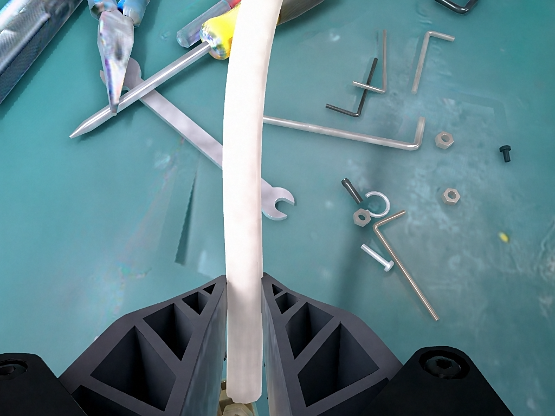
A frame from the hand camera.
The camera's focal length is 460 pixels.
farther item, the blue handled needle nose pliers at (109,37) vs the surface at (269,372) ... blue handled needle nose pliers at (109,37)
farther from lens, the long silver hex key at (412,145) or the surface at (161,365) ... long silver hex key at (412,145)
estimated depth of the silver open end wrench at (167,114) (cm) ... 25
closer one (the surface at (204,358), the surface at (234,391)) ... surface at (204,358)
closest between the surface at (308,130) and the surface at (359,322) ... surface at (359,322)
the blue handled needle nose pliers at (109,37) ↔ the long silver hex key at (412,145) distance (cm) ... 18
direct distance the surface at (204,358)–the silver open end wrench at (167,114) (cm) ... 20
